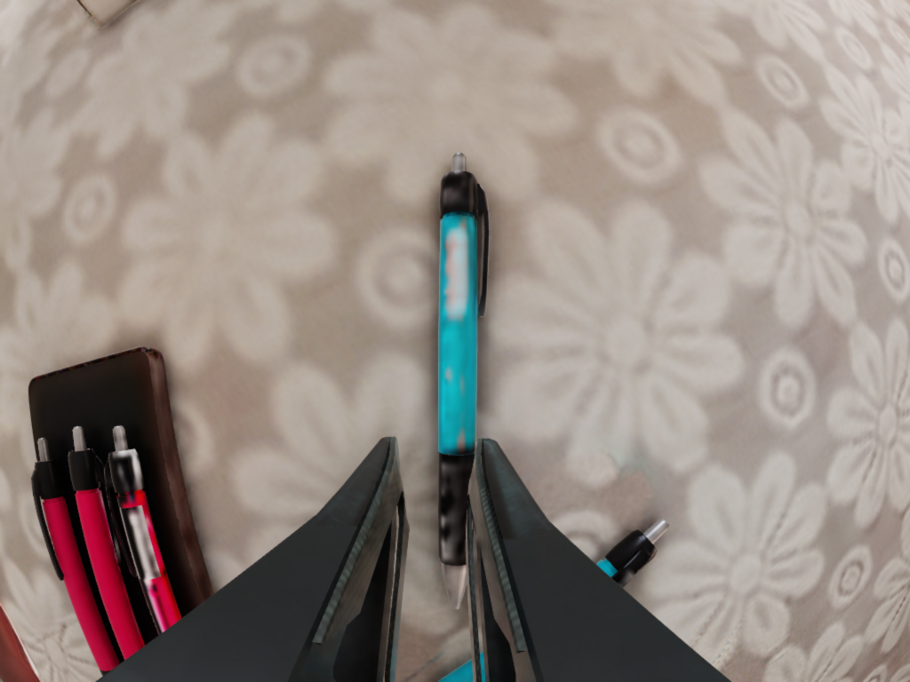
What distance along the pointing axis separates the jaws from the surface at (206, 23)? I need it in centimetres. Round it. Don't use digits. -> thirteen centimetres
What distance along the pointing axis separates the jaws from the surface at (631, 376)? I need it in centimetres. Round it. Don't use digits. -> four centimetres
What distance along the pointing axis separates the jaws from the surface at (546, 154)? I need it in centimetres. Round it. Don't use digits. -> eight centimetres
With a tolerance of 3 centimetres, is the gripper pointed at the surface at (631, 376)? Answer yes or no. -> no
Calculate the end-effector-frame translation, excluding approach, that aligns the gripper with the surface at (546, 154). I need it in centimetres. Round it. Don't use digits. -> right by four centimetres and up by five centimetres
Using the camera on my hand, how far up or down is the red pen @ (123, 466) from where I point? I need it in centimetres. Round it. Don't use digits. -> down by two centimetres
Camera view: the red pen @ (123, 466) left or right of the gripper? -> left
